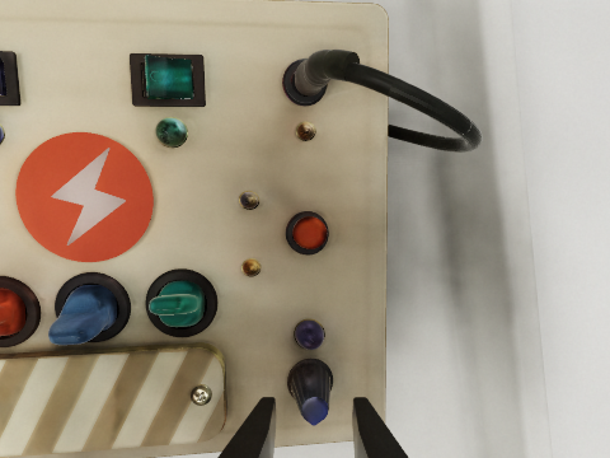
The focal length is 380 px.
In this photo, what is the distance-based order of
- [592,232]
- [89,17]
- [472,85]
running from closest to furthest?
[89,17]
[472,85]
[592,232]

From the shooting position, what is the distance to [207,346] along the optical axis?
0.129 meters

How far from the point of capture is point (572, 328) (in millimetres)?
183

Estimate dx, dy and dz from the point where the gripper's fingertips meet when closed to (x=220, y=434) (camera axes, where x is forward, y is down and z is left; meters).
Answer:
(0.017, 0.016, 0.032)

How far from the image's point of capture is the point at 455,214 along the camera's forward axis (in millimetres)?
160

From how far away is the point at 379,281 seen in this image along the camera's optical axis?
0.436ft

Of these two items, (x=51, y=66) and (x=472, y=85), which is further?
(x=472, y=85)

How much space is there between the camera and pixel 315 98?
12.3 cm

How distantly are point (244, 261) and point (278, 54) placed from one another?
0.067 meters

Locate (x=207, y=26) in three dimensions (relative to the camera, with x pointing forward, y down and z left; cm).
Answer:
(11.9, -6.2, 3.0)

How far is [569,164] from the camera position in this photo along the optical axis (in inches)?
6.75

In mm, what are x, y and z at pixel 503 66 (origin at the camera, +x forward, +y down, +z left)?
(131, -56, -69)

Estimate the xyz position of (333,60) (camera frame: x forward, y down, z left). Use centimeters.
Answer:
(8.9, -3.9, -0.7)

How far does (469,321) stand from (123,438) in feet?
0.460

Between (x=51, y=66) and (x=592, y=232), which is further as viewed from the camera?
(x=592, y=232)

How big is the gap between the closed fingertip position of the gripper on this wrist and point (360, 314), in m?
0.034

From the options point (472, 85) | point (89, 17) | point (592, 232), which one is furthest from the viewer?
point (592, 232)

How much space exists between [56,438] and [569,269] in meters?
0.217

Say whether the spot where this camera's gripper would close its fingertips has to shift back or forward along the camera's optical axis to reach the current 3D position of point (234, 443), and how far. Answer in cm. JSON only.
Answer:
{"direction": "back", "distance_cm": 2.2}

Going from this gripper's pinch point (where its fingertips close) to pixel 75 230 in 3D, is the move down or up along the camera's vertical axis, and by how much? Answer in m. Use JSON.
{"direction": "up", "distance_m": 0.055}

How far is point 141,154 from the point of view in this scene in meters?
0.123

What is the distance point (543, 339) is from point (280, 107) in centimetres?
16.4

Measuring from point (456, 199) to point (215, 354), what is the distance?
11.1 centimetres

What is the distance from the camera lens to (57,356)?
4.87 inches

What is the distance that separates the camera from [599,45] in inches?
6.50

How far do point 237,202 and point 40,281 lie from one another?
0.219 ft
